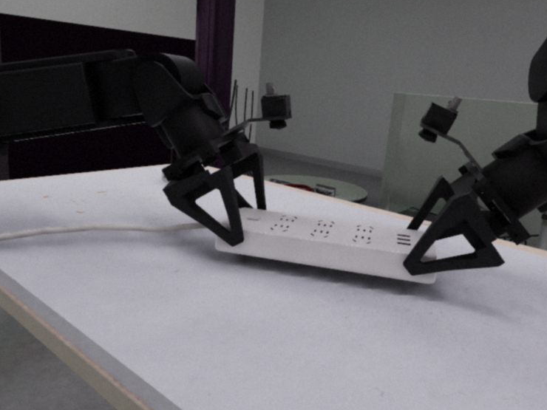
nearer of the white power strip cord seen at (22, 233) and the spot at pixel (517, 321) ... spot at pixel (517, 321)
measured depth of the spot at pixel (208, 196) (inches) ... 29.6
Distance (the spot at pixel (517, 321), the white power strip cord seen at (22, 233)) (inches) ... 18.9
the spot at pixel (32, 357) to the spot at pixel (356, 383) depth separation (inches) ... 47.0
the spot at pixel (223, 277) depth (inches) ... 17.7
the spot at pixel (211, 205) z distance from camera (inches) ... 27.5
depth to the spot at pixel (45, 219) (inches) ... 22.8
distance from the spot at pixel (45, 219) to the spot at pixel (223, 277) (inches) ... 10.7
